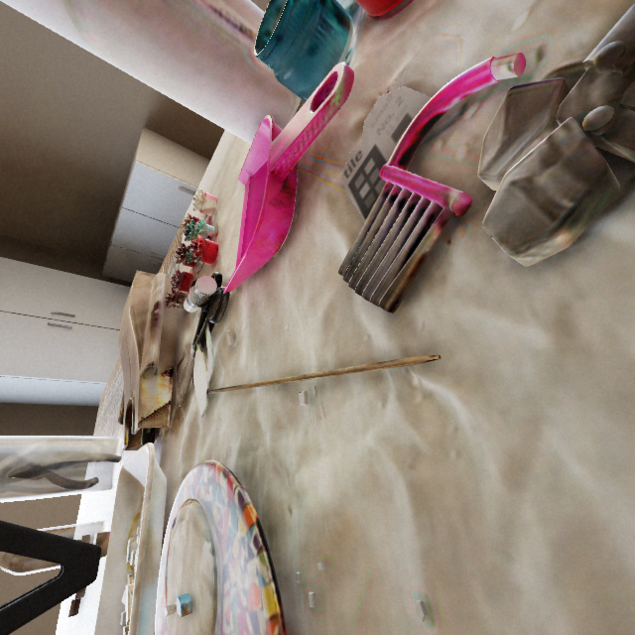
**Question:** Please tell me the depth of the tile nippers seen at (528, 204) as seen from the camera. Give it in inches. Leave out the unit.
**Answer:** 3.9

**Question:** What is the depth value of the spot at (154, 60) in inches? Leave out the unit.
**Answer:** 9.5

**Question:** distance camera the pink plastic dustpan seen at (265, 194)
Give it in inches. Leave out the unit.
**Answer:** 8.9

